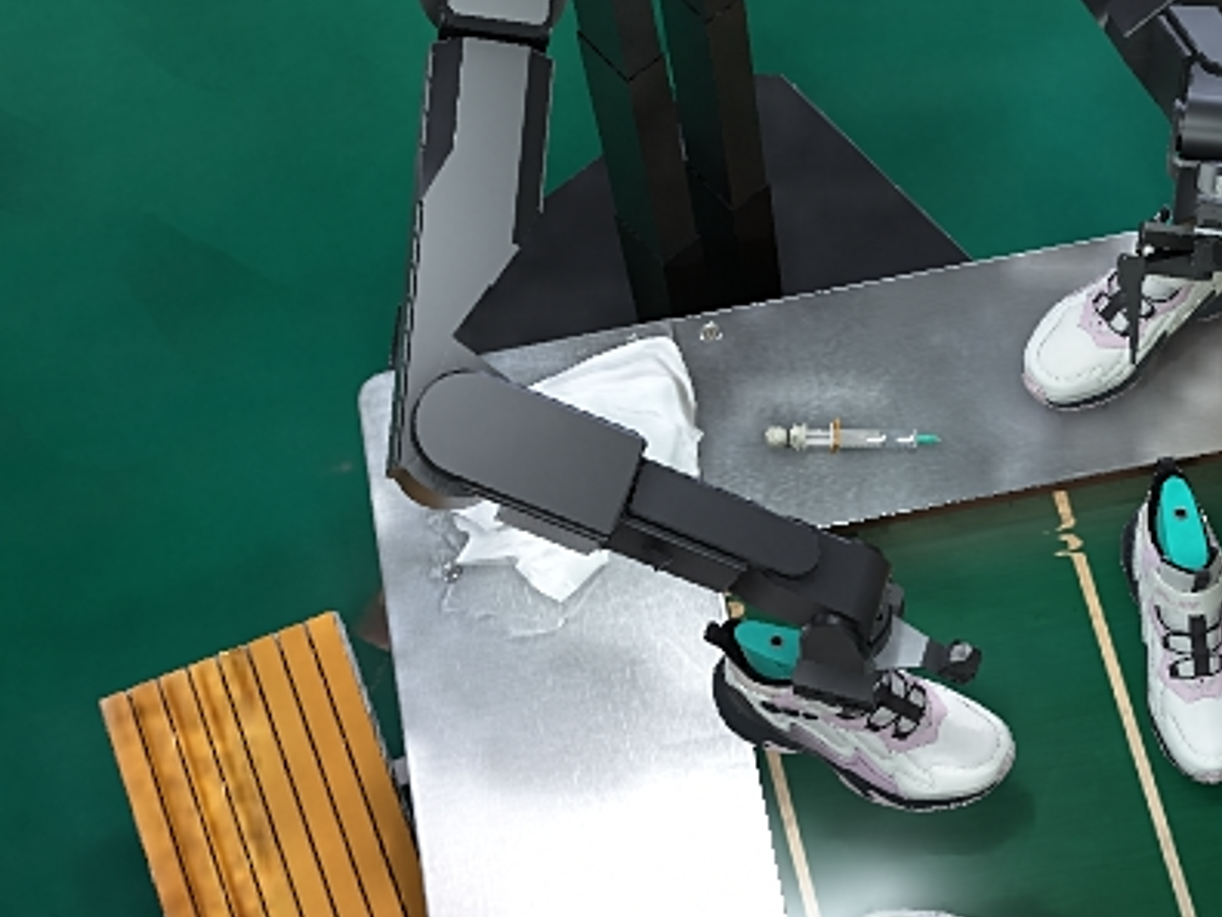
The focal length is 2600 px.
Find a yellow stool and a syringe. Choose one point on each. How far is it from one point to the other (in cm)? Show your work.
Yellow stool: at (279, 733), depth ≈ 257.7 cm
Syringe: at (800, 436), depth ≈ 235.1 cm
Gap in the image plane ≈ 59.0 cm
Depth gap = 257.7 − 235.1 = 22.6 cm
Total distance = √(gap in the image plane² + depth gap²) = √(59.0² + 22.6²) = 63.2 cm
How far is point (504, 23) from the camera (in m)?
1.891
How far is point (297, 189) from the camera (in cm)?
342.6
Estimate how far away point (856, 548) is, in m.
1.953
